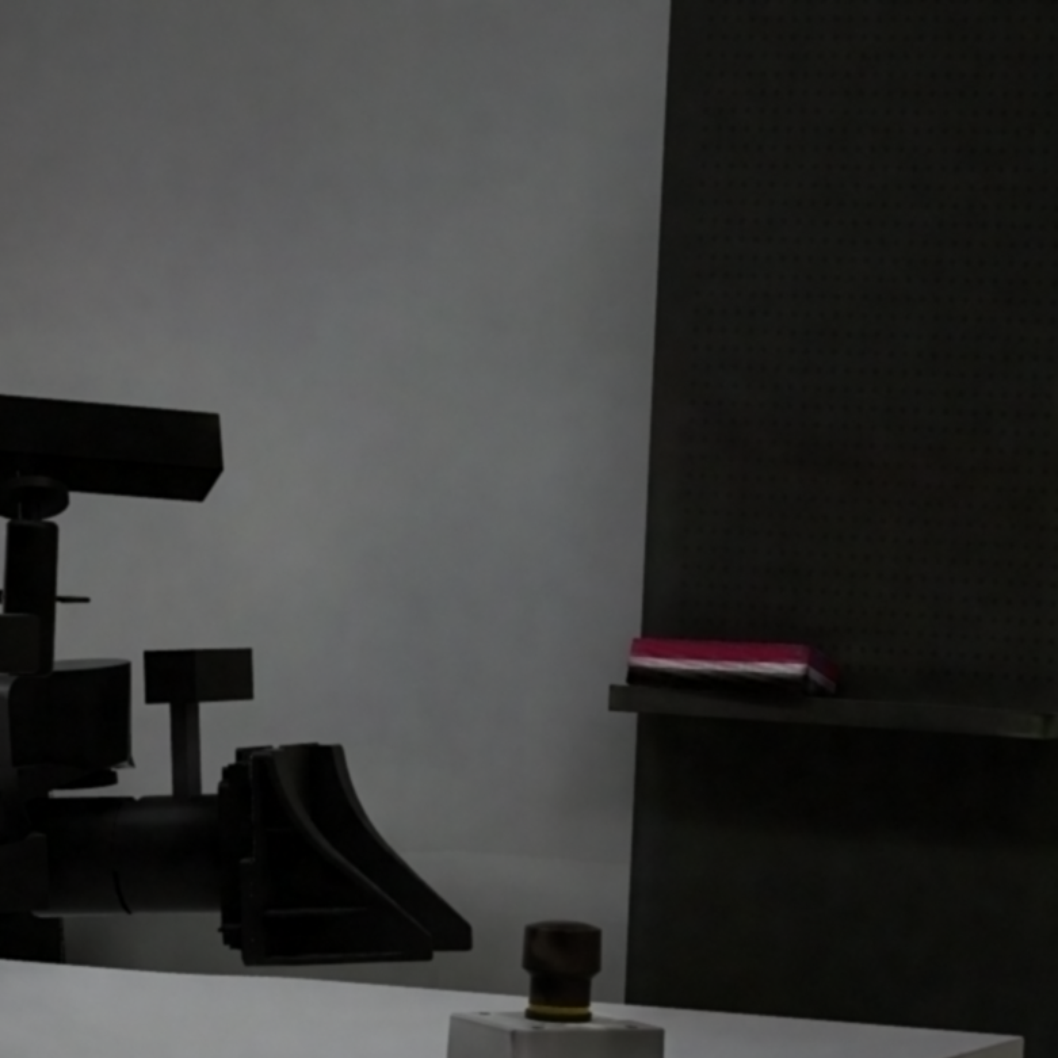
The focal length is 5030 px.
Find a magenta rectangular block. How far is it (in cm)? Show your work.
Position in the image: (702, 672)
Endpoints: (628, 659), (836, 673)
Size in the image = √((836 − 628)² + (673 − 659)²) = 208 px
Real size ≈ 13.9 cm
Distance from the camera = focal length × real size ÷ size in the image = 5030 × 13.9 ÷ 208 = 336.1 cm
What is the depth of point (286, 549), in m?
3.449
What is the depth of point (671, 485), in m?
3.321
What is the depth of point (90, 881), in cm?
238.2
